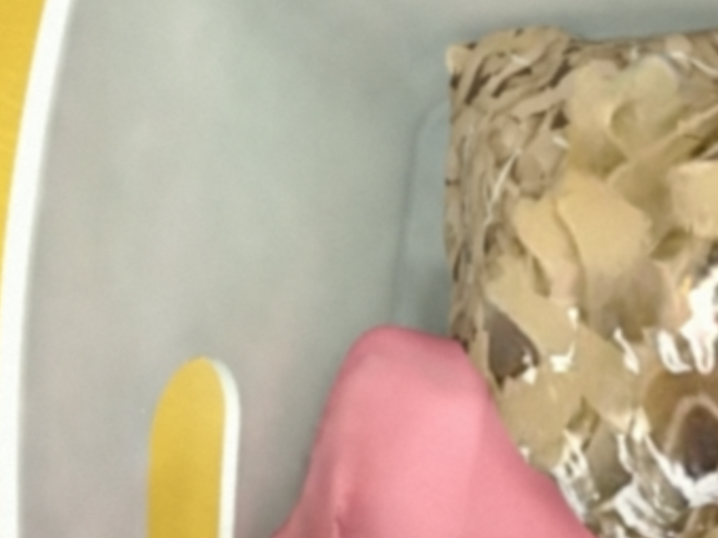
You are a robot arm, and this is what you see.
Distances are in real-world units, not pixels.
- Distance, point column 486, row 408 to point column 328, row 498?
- 0.038 metres
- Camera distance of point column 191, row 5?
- 0.139 metres
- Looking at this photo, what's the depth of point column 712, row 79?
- 0.140 metres
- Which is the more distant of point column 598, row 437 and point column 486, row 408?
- point column 486, row 408
